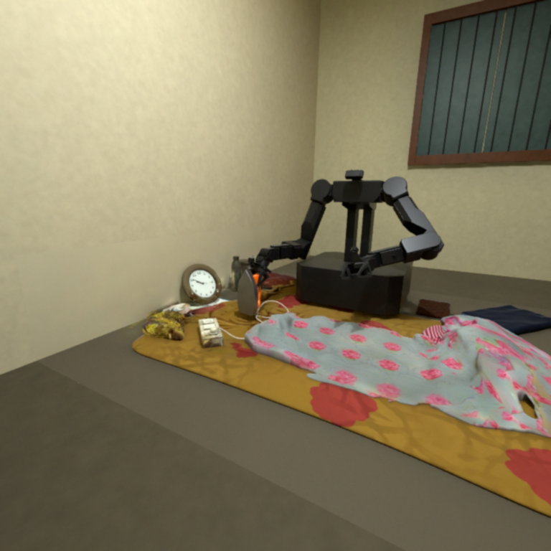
(1) How far into the scene is the brown round clock at <202, 280>, counting from the camera? Answer in feet.
Solution: 6.0
(2) What's the range from the camera to the rust brown mat at <443, 310>? Answer in feet.
Solution: 5.7
(3) Between the white power strip at <206, 337> and the grey floral cloth at <483, 371>, what's closest to the camera?
Solution: grey floral cloth
(4) distance camera the point at <4, 203>
Answer in feet.
Solution: 3.3
(5) 1 foot — is the point at <490, 400> closer than that to the camera?
Solution: No.
(6) Quick one: the point at <255, 467> or the point at <85, 149>, which is farther out from the camera?
Solution: point at <85, 149>
(7) If I'm looking through this camera, how far away is the point at <412, 352>? Answer in feet.
Solution: 4.1
